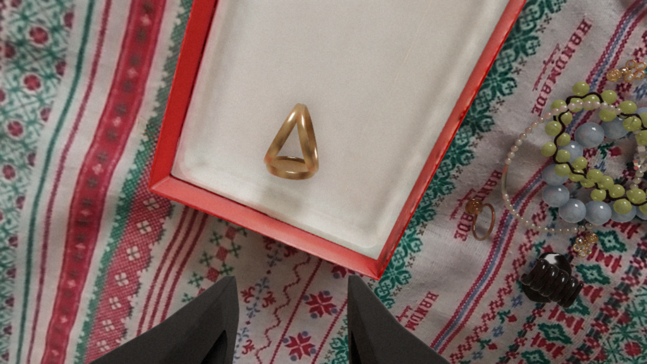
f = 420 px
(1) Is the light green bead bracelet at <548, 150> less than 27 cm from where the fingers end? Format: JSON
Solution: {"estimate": true}
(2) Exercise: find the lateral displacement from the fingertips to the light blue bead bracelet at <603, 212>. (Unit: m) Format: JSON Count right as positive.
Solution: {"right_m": 0.138}
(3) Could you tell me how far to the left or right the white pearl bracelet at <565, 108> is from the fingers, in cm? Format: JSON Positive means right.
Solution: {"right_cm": 11.1}
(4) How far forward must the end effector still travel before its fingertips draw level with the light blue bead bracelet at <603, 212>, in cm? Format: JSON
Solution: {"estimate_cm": 7.6}
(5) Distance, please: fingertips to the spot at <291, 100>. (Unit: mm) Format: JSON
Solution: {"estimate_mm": 79}
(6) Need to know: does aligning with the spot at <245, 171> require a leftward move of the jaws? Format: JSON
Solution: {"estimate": true}
